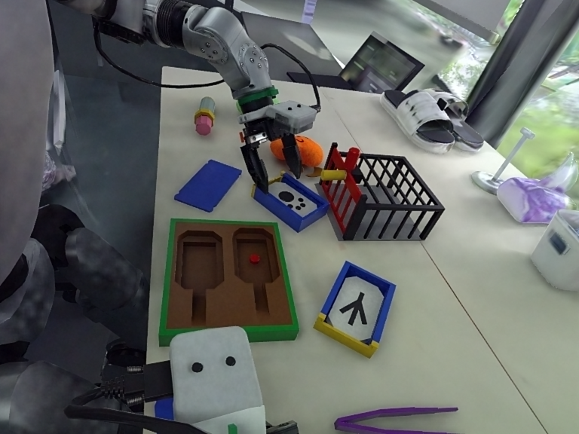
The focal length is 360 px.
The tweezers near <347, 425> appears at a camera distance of 0.325 metres.
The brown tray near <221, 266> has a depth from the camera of 0.430 metres.
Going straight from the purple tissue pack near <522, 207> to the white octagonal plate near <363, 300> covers 0.415 metres.
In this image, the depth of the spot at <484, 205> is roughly 0.692 metres.
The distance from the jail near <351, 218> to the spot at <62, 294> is 1.104 metres.
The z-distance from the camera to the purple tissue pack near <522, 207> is 0.651 metres.
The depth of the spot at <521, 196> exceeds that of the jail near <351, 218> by 0.154 metres.
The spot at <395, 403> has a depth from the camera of 0.363 metres.
